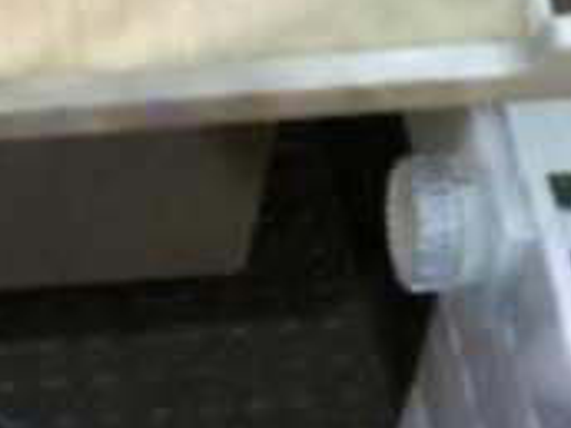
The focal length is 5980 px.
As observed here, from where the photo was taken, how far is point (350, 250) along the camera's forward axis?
11.042 feet

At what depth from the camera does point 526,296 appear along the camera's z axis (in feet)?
8.632

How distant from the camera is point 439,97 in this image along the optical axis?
8.351 ft

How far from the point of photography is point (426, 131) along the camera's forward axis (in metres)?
3.225

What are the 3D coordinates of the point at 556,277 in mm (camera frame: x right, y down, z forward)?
(117, 27, 2593)

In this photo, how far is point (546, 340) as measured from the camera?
8.548 feet

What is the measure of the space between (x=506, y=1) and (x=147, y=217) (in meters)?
0.632

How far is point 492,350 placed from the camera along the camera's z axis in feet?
8.820

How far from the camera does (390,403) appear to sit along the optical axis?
3.304 metres

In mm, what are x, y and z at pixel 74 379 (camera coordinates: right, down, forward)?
(-116, 91, 3283)

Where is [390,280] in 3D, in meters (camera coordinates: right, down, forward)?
(0.058, 0.037, 3.307)

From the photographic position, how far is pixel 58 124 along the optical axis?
250.5 cm

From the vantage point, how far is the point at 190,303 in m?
3.326
